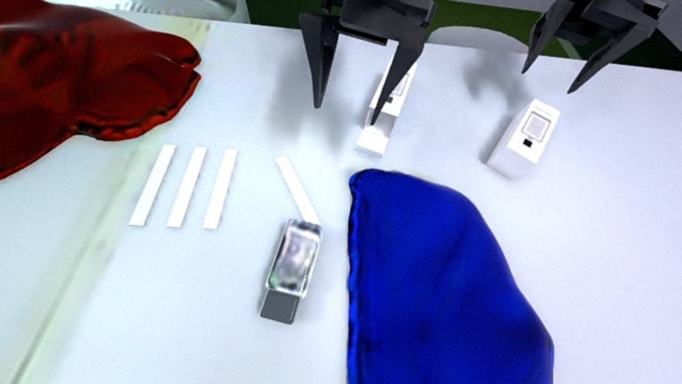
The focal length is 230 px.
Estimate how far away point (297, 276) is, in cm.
22.0
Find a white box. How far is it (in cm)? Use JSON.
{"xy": [536, 124], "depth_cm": 33.3}
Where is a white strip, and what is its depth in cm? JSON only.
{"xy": [296, 184], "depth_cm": 30.3}
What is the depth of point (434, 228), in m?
0.228
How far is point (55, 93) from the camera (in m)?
0.276
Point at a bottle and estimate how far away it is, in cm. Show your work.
Position in the image: (295, 251)
Edges: (285, 293), (304, 221)
Span in the image = sqrt((304 - 285)^2 + (293 - 221)^2) = 74 px
True span: about 7.0 cm
Distance = focal length * true span / span in the image = 230 * 7.0 / 74 = 21.8 cm
